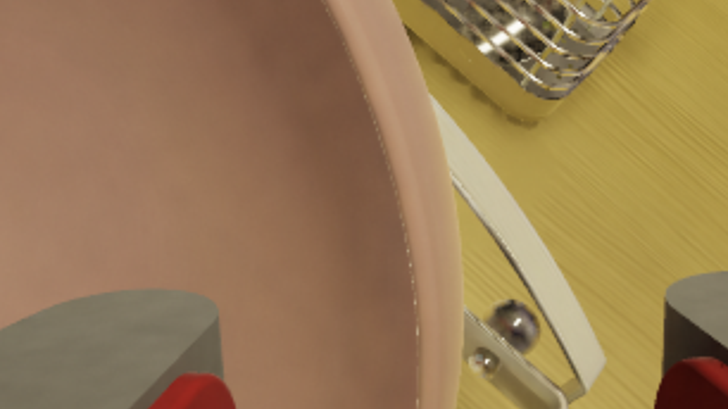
The wire basket @ column 524, row 89 lies at a distance from the white dish rack @ column 517, row 324 of about 16.4 centimetres.
Measured from the camera, the wire basket @ column 524, row 89 is 39.5 centimetres away.
Of the white dish rack @ column 517, row 324 and point column 329, row 293, the more distant from the viewpoint is the white dish rack @ column 517, row 324.
Point column 129, row 82 and point column 151, row 22 are 1.3 centimetres apart.
The distance from the camera to point column 46, row 248 is 19.2 centimetres.
Measured from the camera, point column 151, row 22 is 16.1 centimetres away.
Along the viewing axis, point column 553, row 326 lies beyond point column 129, row 82 by 6.4 centimetres.
